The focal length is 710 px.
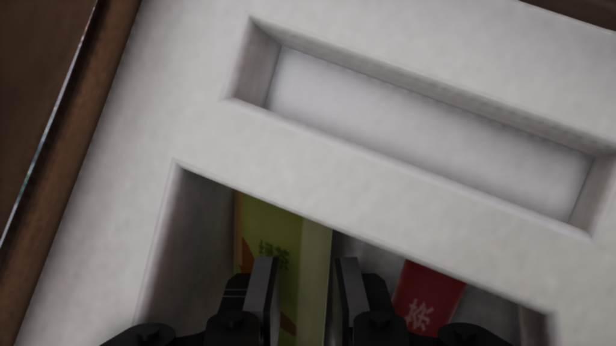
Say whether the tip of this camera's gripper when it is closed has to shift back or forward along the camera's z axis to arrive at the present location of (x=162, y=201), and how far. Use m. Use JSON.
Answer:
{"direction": "back", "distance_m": 0.035}

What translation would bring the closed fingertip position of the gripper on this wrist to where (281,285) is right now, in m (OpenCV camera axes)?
(-0.008, -0.001, 0.017)

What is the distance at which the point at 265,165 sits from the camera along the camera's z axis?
15.9cm

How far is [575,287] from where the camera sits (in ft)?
0.47

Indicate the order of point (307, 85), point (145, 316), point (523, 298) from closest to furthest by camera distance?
point (523, 298) < point (145, 316) < point (307, 85)

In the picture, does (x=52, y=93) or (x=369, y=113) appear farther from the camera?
(x=369, y=113)

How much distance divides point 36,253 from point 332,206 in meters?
0.07

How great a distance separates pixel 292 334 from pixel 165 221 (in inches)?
3.01

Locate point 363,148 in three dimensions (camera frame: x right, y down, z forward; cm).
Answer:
(1.2, -0.6, 15.7)

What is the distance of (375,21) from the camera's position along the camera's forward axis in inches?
6.11

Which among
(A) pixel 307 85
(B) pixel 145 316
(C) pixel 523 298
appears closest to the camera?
(C) pixel 523 298

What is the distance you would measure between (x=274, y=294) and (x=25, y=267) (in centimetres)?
6.1

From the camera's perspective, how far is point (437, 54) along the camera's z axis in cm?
15.2

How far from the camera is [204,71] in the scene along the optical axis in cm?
16.3

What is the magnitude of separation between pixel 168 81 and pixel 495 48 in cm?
7.4

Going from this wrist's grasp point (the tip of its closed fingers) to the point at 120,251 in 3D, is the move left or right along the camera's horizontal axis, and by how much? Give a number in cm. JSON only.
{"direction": "left", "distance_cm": 4.4}

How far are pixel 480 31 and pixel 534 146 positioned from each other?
1.58 inches

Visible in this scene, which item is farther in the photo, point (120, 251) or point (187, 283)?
point (187, 283)

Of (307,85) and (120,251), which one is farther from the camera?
(307,85)

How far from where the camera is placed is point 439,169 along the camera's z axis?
0.594 feet

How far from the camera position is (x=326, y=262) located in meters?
0.20

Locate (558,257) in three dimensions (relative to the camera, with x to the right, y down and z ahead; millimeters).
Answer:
(52, 17, 146)

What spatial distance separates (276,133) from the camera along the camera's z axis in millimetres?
159

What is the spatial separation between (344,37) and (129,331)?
81 mm

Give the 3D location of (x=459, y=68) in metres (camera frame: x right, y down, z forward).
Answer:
(0.032, -0.022, 0.151)

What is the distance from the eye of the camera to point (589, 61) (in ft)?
0.48

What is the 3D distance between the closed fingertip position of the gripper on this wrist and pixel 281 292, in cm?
2.0
